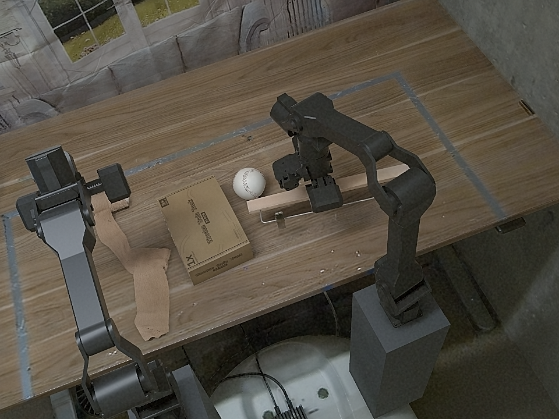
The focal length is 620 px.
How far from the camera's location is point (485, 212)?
1.347 m

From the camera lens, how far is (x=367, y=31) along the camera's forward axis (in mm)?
1685

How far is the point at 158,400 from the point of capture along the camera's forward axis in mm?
1106

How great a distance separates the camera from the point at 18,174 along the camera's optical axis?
4.951 feet

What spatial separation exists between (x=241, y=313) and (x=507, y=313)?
113.5cm

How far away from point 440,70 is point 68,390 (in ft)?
5.090

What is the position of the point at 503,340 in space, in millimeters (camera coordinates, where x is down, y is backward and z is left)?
(432, -2066, -738)

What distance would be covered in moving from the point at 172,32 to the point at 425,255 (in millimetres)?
1233

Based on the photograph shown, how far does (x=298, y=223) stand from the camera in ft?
4.486

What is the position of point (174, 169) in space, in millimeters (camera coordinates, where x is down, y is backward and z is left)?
(-98, -1479, 254)

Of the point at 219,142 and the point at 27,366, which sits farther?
the point at 219,142

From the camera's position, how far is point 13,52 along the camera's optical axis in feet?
4.463

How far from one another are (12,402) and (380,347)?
73.4cm

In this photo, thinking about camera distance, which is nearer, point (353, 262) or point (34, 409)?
point (353, 262)

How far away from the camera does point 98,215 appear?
1398mm

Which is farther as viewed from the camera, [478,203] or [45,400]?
[45,400]

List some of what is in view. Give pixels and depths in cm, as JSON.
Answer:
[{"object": "wooden trouser hanger", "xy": [265, 201], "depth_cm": 130.5}, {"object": "brown cardboard box", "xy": [192, 204], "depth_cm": 133.3}, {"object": "tan bandage wrap", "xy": [150, 302], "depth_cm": 128.7}]

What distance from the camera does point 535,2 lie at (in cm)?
135.0
